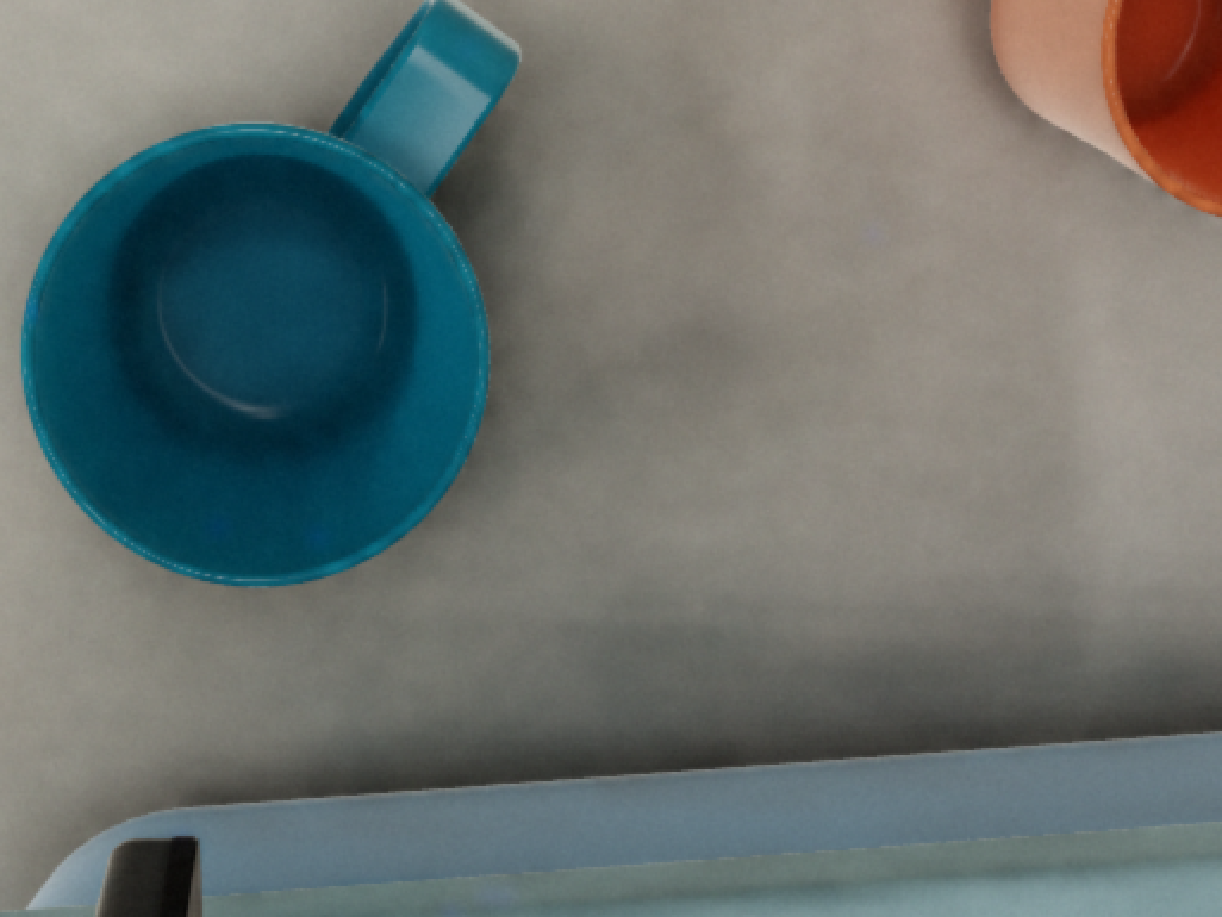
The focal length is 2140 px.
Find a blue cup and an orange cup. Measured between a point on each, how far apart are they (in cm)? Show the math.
Blue cup: at (225, 308), depth ≈ 29.3 cm
Orange cup: at (1146, 20), depth ≈ 28.3 cm
Offset across the image ≈ 12.8 cm
Depth offset = 29.3 − 28.3 = 1.0 cm
Distance = √(offset across the image² + depth offset²) = √(12.8² + 1.0²) = 12.8 cm
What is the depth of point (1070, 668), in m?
0.32
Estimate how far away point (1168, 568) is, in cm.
31.1
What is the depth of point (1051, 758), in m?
0.30
